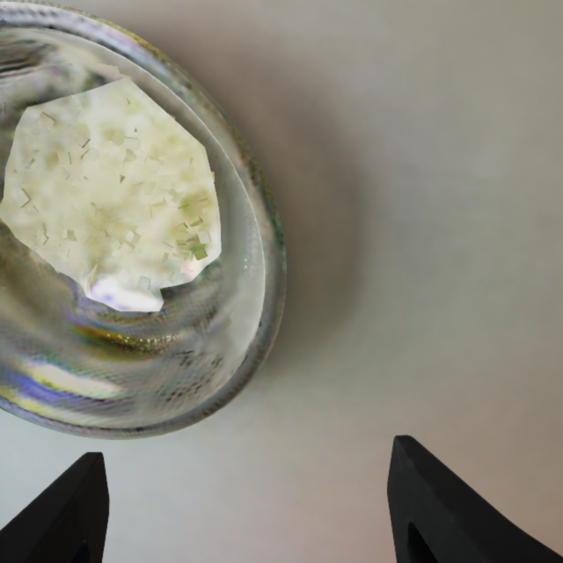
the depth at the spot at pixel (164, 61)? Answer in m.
0.148
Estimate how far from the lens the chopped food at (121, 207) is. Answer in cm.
20.0
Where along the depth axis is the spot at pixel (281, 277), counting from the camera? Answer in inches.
6.7
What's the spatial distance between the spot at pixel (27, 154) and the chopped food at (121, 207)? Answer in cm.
3.4
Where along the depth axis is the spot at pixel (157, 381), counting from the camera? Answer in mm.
225
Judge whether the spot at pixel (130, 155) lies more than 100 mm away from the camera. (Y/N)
Y
